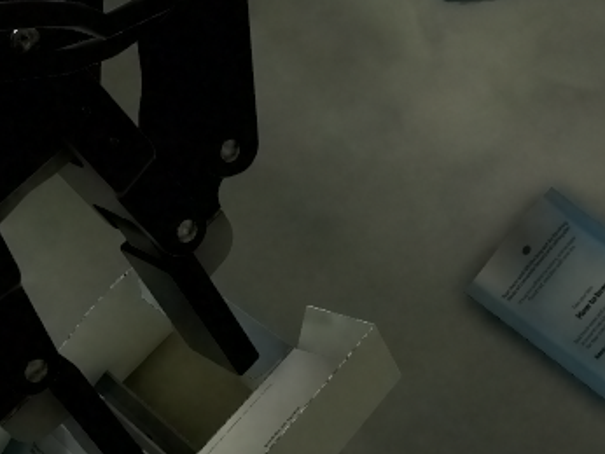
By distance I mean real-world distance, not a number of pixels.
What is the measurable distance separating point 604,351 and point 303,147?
0.160 m

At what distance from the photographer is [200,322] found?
0.249 metres

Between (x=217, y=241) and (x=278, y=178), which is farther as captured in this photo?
(x=278, y=178)

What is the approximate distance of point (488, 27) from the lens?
554 millimetres

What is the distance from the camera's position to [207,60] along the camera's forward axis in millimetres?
227

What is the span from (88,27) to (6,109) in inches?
1.45

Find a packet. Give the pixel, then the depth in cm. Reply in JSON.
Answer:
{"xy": [534, 273], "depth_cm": 48.3}

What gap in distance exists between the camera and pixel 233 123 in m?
0.235

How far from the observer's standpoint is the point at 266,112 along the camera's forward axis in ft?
1.732

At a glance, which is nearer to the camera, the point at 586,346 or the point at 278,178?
the point at 586,346

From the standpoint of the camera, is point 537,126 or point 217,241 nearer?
point 217,241

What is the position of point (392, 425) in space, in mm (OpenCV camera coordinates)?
(37, 81, 458)

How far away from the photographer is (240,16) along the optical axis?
0.229m

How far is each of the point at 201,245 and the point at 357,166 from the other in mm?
276

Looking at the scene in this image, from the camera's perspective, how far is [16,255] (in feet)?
1.607

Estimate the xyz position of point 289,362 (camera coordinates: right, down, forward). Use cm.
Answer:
(-0.4, 4.5, 37.5)

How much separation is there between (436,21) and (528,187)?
10.0 centimetres

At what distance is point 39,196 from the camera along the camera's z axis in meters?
0.504
